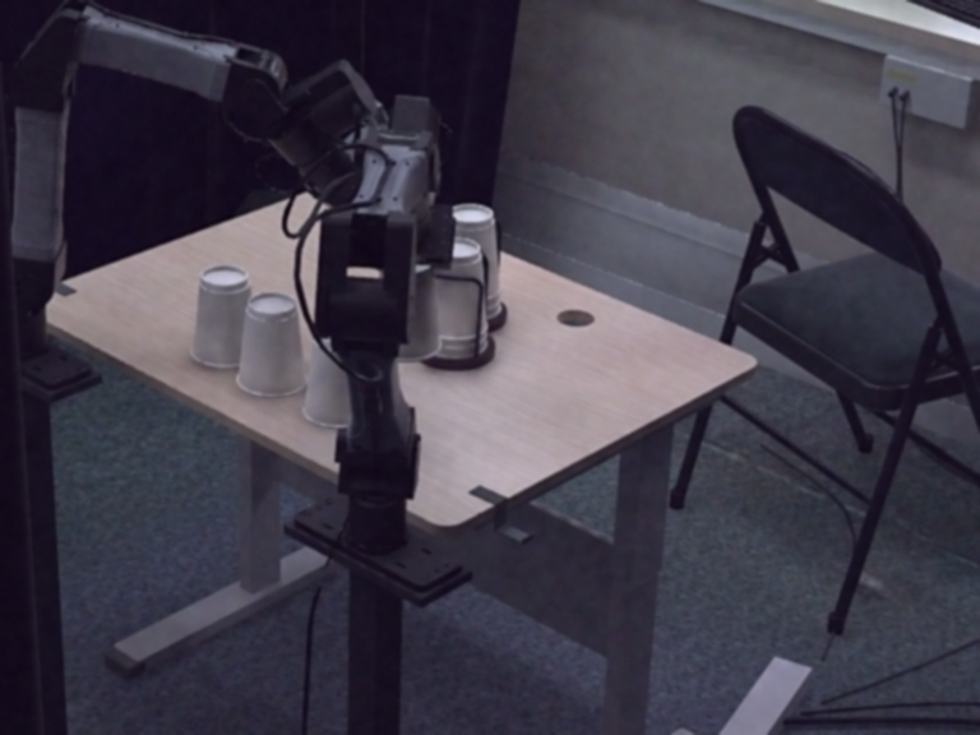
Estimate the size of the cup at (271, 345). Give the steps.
Real size ≈ 13.1 cm
Opposite edges: (271, 292), (271, 397)
Size in pixels = 397 − 292 = 105 px
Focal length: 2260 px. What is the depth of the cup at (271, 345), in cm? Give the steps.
Depth = focal length × real size / size in pixels = 2260 × 13.1 / 105 = 282.0 cm
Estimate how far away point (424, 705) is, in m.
3.31
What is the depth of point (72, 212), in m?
4.28
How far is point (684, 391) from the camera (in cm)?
284.2
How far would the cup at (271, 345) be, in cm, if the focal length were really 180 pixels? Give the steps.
Depth = focal length × real size / size in pixels = 180 × 13.1 / 105 = 22.5 cm
